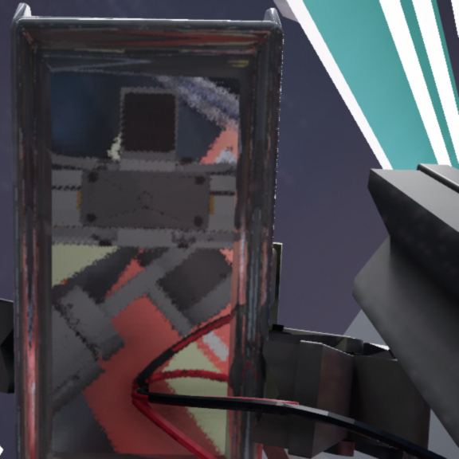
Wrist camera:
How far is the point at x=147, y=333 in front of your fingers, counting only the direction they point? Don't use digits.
One inch.
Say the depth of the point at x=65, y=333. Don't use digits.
Six inches.
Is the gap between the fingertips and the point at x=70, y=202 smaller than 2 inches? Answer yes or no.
Yes.
